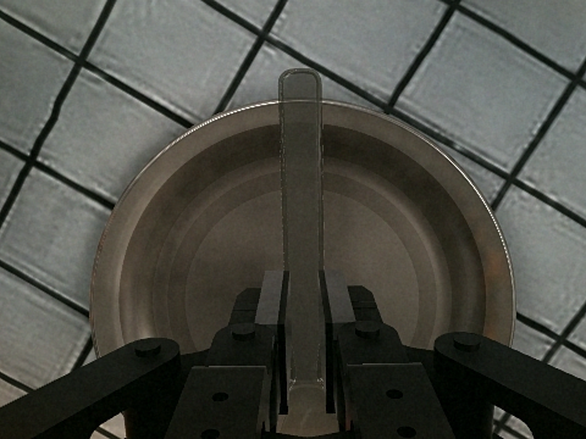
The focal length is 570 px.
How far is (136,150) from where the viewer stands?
0.629 feet

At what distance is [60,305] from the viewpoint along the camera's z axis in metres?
0.20

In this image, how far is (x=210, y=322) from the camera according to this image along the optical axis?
0.20 metres

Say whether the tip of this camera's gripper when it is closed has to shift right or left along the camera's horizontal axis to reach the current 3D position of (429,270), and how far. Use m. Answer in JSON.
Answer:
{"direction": "right", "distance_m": 0.044}

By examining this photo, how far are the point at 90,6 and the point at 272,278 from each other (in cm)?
11.0

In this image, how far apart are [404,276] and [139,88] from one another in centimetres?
11.0

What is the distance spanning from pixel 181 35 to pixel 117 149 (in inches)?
1.70

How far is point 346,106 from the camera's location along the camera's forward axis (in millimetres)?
174

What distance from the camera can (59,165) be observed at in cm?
19.3

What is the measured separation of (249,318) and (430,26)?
0.11 meters

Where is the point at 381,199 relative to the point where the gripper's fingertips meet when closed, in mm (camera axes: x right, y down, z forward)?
(27, -32, 40)

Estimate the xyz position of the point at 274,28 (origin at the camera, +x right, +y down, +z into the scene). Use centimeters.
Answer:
(-0.6, -6.2, 18.5)

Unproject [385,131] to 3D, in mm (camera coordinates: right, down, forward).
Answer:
(29, -28, 180)

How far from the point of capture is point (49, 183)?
19.4 cm

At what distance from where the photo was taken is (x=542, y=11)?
0.18m

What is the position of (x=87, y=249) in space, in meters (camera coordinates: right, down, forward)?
(-0.072, 0.010, 0.197)

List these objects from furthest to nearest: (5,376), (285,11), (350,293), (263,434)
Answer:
(5,376) > (285,11) > (350,293) > (263,434)

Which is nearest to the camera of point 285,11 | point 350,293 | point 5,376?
point 350,293

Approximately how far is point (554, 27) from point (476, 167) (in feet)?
0.17

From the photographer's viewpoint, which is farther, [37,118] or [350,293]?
[37,118]

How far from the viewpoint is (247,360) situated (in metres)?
0.10

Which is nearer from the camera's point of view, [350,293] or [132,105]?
[350,293]

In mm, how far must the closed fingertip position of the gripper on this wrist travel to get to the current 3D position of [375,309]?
23

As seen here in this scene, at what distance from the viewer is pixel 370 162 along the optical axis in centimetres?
19.0

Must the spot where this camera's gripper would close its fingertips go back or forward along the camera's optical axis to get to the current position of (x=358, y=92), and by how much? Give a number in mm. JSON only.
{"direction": "forward", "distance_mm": 35}
